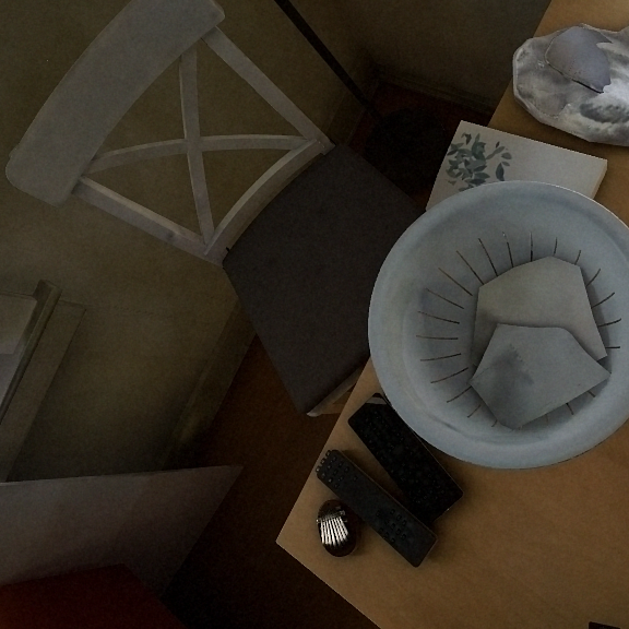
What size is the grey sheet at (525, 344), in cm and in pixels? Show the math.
Real span ≈ 14.3 cm
Edge pixels: (470, 362), (595, 323)
Apparent span = √((595 − 470)² + (362 − 323)²) = 131 px
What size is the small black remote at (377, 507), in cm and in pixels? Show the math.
Real span ≈ 17.3 cm
Edge pixels: (322, 458), (429, 554)
Apparent span = √((429 − 322)² + (554 − 458)²) = 144 px
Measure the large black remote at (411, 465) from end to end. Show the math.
Real span ≈ 15.8 cm
Edge pixels: (361, 406), (447, 509)
Apparent span = √((447 − 361)² + (509 − 406)²) = 134 px
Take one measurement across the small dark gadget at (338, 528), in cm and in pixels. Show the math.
Real span ≈ 6.8 cm
Edge pixels: (329, 500), (347, 554)
Apparent span = √((347 − 329)² + (554 − 500)²) = 57 px
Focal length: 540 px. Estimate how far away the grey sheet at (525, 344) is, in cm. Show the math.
Distance from the camera = focal length × real span ÷ apparent span = 540 × 14.3 ÷ 131 = 58.9 cm
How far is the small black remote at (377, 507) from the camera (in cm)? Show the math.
Distance from the camera = focal length × real span ÷ apparent span = 540 × 17.3 ÷ 144 = 64.9 cm
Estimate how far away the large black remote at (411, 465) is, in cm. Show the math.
Distance from the camera = focal length × real span ÷ apparent span = 540 × 15.8 ÷ 134 = 63.7 cm
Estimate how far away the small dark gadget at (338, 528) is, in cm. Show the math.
Distance from the camera = focal length × real span ÷ apparent span = 540 × 6.8 ÷ 57 = 64.4 cm
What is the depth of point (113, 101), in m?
0.808
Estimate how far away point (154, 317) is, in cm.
131.9
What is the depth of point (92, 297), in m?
1.144
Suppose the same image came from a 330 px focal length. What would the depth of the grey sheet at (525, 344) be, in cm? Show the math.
Distance from the camera = focal length × real span ÷ apparent span = 330 × 14.3 ÷ 131 = 36.0 cm
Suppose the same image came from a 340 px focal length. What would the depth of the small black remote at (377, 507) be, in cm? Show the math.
Distance from the camera = focal length × real span ÷ apparent span = 340 × 17.3 ÷ 144 = 40.8 cm
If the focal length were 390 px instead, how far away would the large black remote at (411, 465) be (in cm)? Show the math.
Distance from the camera = focal length × real span ÷ apparent span = 390 × 15.8 ÷ 134 = 46.0 cm
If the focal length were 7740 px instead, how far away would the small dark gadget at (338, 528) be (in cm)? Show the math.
Distance from the camera = focal length × real span ÷ apparent span = 7740 × 6.8 ÷ 57 = 923.4 cm
